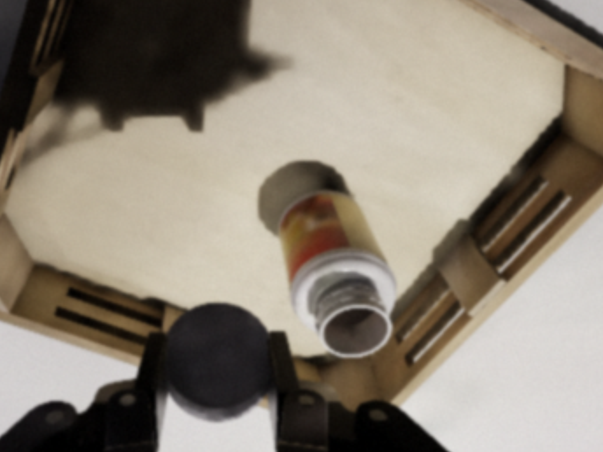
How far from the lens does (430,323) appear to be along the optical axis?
35.2 cm

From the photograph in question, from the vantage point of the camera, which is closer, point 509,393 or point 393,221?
point 393,221

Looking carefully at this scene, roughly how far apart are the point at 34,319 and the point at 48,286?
1.20 inches

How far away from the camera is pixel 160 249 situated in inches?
12.65

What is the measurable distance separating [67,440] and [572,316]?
0.383 m

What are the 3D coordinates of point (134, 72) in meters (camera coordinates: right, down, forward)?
(-0.093, -0.085, 0.255)

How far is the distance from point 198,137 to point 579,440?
1.440 feet

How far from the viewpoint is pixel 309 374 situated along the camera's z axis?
1.272 feet

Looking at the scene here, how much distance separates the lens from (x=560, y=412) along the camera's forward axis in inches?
18.61

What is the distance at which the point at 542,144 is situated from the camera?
319 mm

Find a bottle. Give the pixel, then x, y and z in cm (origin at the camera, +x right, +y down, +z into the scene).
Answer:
[330, 305], at (1.1, 3.7, 24.5)

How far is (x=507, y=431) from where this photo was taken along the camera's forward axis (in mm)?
480

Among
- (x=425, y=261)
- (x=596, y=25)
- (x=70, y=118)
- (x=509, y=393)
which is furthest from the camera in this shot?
(x=509, y=393)

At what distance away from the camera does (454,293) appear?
1.101 ft

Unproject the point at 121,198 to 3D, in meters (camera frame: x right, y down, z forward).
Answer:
(-0.114, -0.017, 0.296)

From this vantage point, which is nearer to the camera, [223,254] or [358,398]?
[223,254]

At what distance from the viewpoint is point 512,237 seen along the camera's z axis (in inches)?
12.56

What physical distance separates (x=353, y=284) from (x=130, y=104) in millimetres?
156
